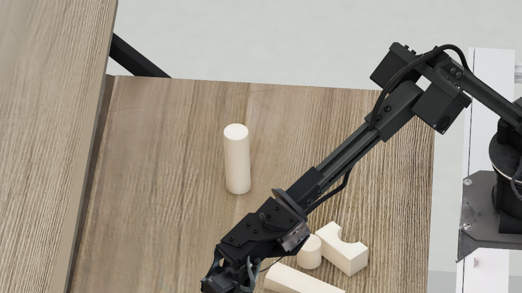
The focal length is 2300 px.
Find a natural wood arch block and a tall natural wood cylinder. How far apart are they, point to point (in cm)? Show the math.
Natural wood arch block: at (350, 257), depth ~ 264.5 cm
Tall natural wood cylinder: at (239, 135), depth ~ 270.1 cm
Gap across the image ~ 19.3 cm
Depth gap = 270.1 - 264.5 = 5.6 cm
Total distance = sqrt(gap across the image**2 + depth gap**2) = sqrt(19.3**2 + 5.6**2) = 20.1 cm
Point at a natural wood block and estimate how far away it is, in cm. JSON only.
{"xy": [302, 284], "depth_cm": 263.8}
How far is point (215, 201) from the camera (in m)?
2.750
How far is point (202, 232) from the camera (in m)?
2.713
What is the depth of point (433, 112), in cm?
241.3
